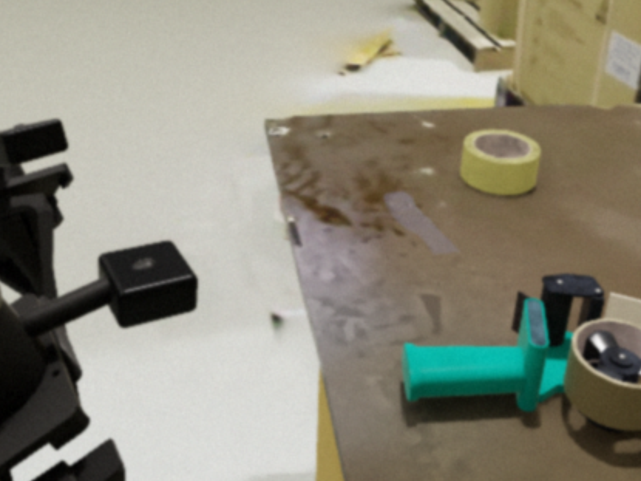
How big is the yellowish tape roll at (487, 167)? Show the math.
True span ≈ 10.0 cm
Opposite edges: (462, 157), (538, 167)
Span in pixels = √((538 − 462)² + (167 − 157)²) = 77 px
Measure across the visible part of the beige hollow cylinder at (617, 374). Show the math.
True span ≈ 9.5 cm
Opposite edges: (603, 425), (633, 323)
Span in pixels = √((633 − 603)² + (425 − 323)²) = 106 px
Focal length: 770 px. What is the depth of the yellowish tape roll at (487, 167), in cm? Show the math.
Depth = focal length × true span ÷ span in pixels = 770 × 10.0 ÷ 77 = 100.0 cm
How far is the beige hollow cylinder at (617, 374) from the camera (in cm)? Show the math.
Depth = focal length × true span ÷ span in pixels = 770 × 9.5 ÷ 106 = 69.0 cm
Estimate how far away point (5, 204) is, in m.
0.56
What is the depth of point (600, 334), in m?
0.68
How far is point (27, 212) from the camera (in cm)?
55.8
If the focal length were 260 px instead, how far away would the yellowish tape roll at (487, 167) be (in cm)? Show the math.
Depth = focal length × true span ÷ span in pixels = 260 × 10.0 ÷ 77 = 33.8 cm
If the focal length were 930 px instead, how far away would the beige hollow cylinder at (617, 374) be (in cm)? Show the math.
Depth = focal length × true span ÷ span in pixels = 930 × 9.5 ÷ 106 = 83.3 cm
